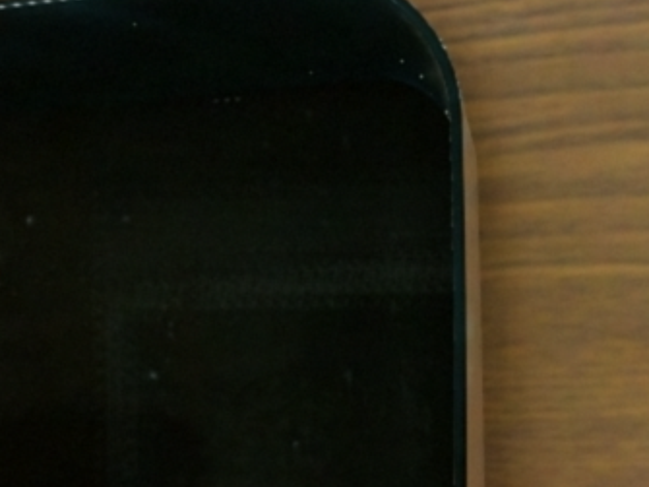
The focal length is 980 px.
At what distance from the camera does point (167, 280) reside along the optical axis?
0.601 ft

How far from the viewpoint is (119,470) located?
0.183m

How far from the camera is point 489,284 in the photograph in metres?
0.173

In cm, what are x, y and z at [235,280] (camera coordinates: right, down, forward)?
(-1.5, 0.6, 17.8)

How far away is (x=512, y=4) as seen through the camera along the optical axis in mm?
176

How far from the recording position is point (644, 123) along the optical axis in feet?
0.542

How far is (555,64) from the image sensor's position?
172mm

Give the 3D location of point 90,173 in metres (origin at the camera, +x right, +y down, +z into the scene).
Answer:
(-0.043, -0.013, 0.191)

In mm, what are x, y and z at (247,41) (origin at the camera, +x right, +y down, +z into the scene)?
(-12, -33, 162)

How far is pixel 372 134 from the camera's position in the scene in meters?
0.171

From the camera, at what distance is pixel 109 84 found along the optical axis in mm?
182

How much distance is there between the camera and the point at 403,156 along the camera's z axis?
16.8 cm
